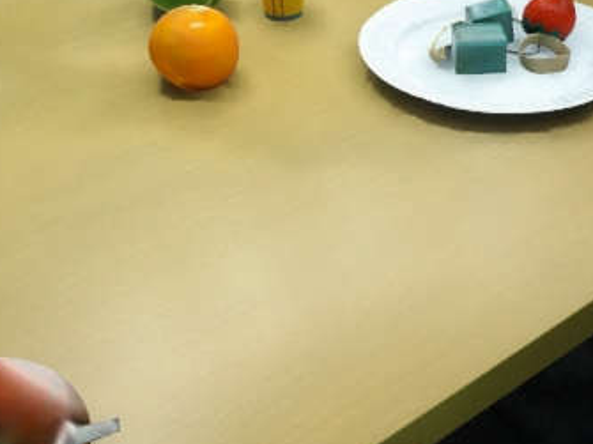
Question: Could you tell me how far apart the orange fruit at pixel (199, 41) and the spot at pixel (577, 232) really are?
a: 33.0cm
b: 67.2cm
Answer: a

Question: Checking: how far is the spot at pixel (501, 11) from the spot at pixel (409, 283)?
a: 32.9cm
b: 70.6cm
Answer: a

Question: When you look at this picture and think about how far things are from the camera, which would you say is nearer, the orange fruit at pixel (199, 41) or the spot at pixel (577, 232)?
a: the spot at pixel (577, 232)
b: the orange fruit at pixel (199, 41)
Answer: a

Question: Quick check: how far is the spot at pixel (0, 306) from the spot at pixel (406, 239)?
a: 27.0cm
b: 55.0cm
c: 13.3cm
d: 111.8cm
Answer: a

